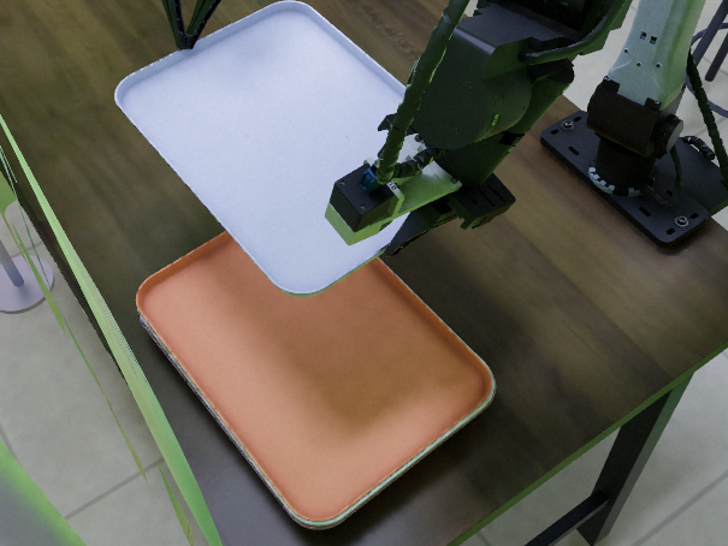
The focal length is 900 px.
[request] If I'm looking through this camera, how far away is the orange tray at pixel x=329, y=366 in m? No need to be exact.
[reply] 0.84 m
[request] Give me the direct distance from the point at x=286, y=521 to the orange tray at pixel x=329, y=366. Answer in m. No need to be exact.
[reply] 0.14 m
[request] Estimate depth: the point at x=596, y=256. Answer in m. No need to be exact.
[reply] 0.95 m
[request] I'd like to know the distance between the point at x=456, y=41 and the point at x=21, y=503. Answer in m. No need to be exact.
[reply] 0.41 m
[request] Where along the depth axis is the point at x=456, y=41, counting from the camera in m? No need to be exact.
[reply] 0.51 m
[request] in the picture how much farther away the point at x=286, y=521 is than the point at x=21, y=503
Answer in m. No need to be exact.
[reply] 0.63 m
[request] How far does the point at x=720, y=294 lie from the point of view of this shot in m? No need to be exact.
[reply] 0.91 m
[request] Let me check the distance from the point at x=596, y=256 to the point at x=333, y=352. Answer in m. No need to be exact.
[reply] 0.30 m
